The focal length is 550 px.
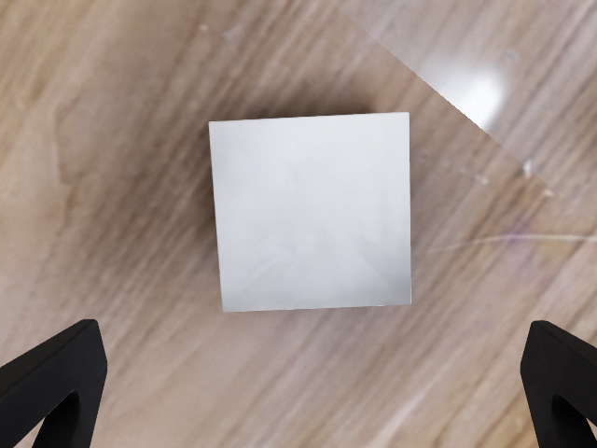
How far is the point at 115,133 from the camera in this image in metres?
0.200

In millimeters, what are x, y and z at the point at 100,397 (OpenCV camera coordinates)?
(-42, 36, 115)

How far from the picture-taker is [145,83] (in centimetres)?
19.7

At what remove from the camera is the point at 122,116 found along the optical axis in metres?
0.199

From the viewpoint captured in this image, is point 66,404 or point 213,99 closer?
point 66,404

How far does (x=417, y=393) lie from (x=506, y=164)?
9.4 centimetres

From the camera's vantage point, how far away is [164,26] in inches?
7.61

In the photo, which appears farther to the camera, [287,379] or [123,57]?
[287,379]

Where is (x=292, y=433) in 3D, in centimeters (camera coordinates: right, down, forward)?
(-0.2, 8.3, 22.0)

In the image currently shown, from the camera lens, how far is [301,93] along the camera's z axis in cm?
19.7

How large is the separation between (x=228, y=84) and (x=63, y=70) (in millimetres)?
59

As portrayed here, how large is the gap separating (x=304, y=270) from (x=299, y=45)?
0.086m

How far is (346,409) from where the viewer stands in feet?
0.717

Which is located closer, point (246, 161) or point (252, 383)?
point (246, 161)

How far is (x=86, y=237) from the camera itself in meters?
0.207

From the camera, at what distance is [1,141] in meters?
0.201

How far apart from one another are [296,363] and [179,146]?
0.094m
